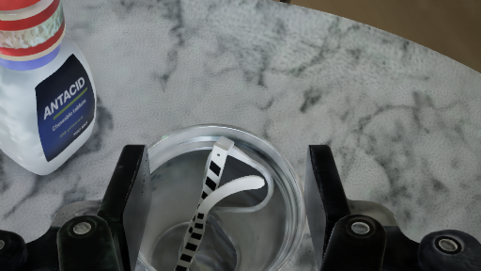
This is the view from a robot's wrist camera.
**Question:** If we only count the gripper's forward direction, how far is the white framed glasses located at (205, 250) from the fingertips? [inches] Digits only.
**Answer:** 5.0

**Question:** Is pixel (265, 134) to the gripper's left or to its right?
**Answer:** right

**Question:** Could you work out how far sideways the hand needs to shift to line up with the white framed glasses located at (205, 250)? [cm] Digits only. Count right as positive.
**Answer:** -2.0

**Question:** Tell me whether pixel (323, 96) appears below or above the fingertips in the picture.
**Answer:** Above.

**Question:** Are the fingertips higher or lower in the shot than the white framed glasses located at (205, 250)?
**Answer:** Higher.

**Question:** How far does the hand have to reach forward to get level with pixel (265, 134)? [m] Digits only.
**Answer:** 0.240

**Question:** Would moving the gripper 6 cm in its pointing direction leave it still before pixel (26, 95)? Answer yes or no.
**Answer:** Yes.

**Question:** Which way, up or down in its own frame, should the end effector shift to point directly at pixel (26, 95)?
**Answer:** down

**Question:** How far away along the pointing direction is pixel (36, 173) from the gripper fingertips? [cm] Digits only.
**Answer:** 17.5

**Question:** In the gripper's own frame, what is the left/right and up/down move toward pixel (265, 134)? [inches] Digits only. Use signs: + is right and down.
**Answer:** 1.0, 4.9

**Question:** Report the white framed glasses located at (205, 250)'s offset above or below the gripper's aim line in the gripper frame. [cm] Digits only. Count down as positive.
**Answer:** 15.2

